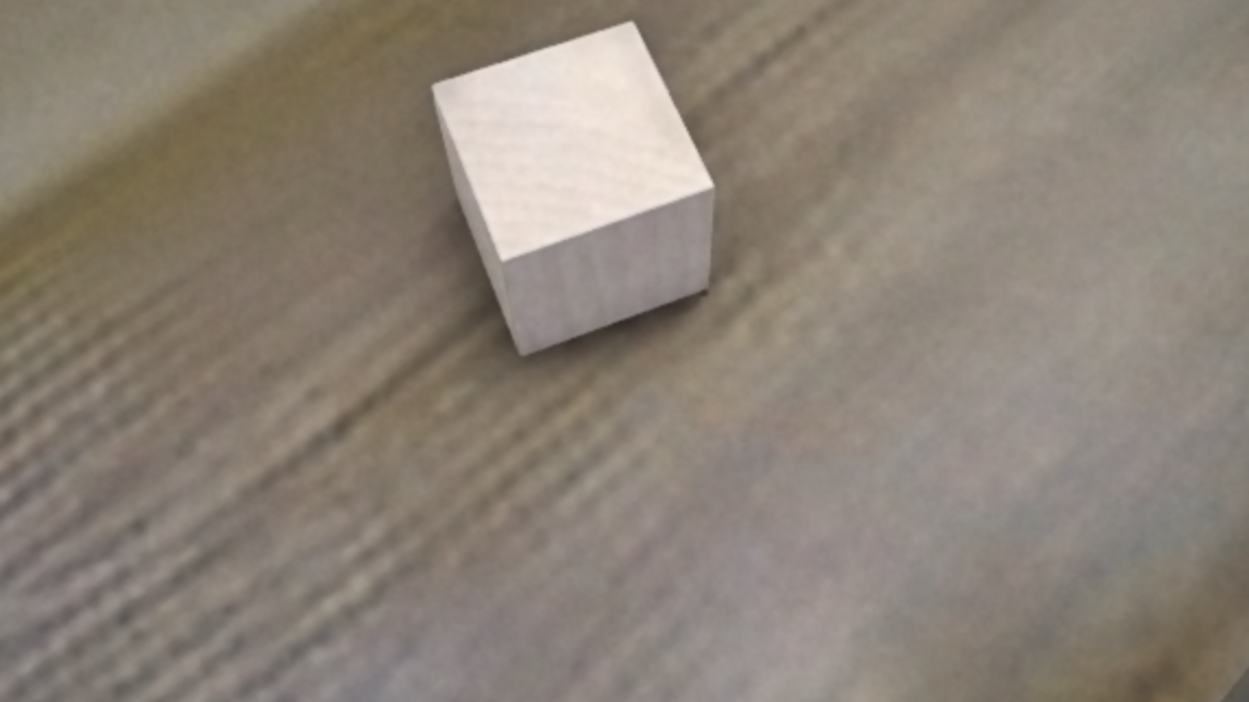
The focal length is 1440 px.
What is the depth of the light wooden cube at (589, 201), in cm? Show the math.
Real size ≈ 4.0 cm
Endpoints: (534, 52), (631, 315)
Apparent size = √((631 - 534)² + (315 - 52)²) = 280 px
Depth = focal length × real size / apparent size = 1440 × 4.0 / 280 = 20.6 cm
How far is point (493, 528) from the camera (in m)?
0.194
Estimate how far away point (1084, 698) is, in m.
0.185
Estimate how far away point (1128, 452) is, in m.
0.202
